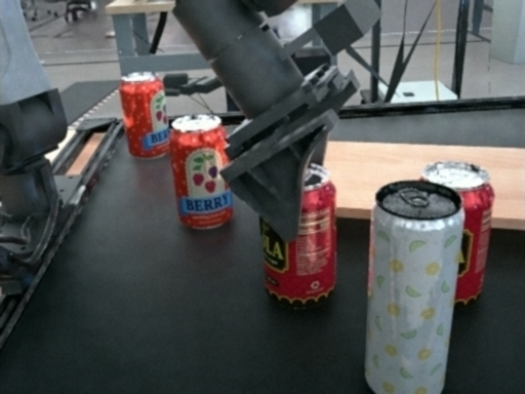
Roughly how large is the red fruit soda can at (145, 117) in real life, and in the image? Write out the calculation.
Actual span ≈ 13.3 cm
Endpoints: (138, 73), (152, 158)
Span in pixels = √((152 − 138)² + (158 − 73)²) = 86 px
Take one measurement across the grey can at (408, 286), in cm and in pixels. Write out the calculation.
Actual span ≈ 5.6 cm
Endpoints: (368, 285), (455, 289)
Span in pixels = √((455 − 368)² + (289 − 285)²) = 87 px
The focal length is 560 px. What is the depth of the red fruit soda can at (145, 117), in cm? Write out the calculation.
Depth = focal length × actual span / span in pixels = 560 × 13.3 / 86 = 86.6 cm
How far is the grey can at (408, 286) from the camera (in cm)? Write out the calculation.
Depth = focal length × actual span / span in pixels = 560 × 5.6 / 87 = 36.0 cm
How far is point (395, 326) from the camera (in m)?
0.37
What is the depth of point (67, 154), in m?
0.85
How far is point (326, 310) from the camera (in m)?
0.51
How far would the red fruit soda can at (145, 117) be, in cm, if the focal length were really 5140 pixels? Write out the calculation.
Depth = focal length × actual span / span in pixels = 5140 × 13.3 / 86 = 794.9 cm
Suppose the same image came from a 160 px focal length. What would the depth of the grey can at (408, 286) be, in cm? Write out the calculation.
Depth = focal length × actual span / span in pixels = 160 × 5.6 / 87 = 10.3 cm
